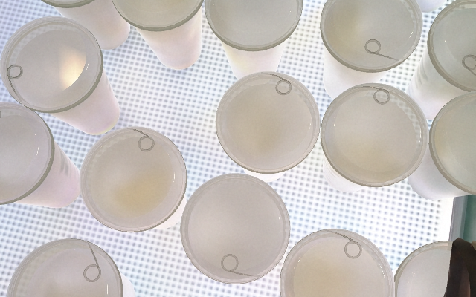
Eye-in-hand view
Query: Tell me the along-axis distance from the gripper's tips to the spot at pixel (272, 55). Report lengths in centimeters. No need to be exact. Write numbers in words.
Result: thirty-nine centimetres
Query: On which side, left or right, of the fingers is the white cup at (129, 176)?
Result: left
Query: Would moving the gripper 70 centimetres in its pointing direction leave it still before the spot at pixel (100, 80)?
Result: no
